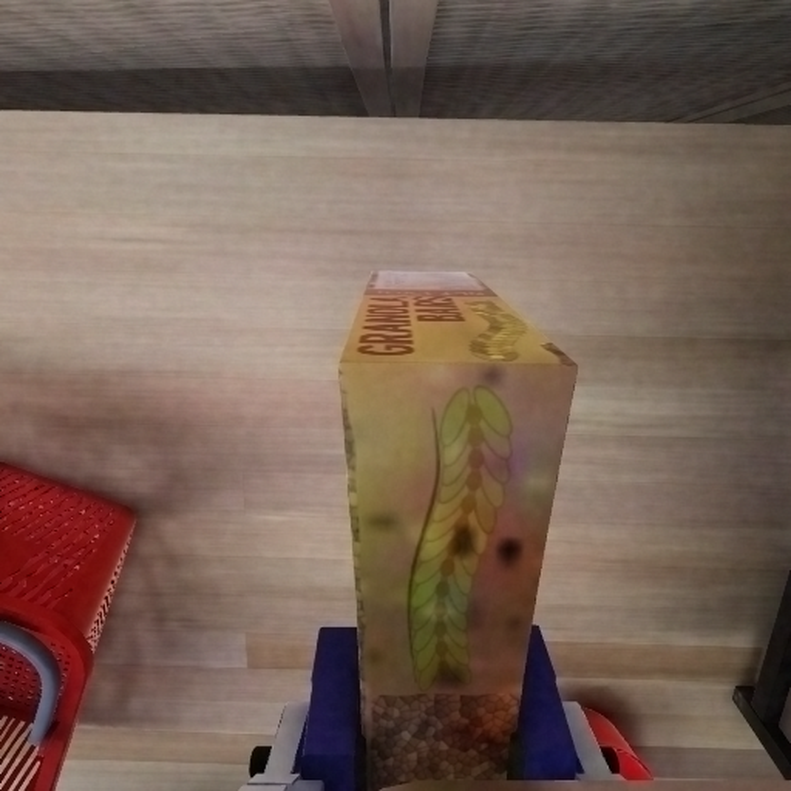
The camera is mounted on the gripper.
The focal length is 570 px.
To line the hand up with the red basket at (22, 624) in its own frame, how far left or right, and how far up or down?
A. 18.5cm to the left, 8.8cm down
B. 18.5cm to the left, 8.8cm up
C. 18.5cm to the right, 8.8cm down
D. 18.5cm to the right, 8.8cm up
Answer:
A. 18.5cm to the left, 8.8cm down
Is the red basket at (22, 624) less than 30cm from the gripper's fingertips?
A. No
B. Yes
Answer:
B. Yes
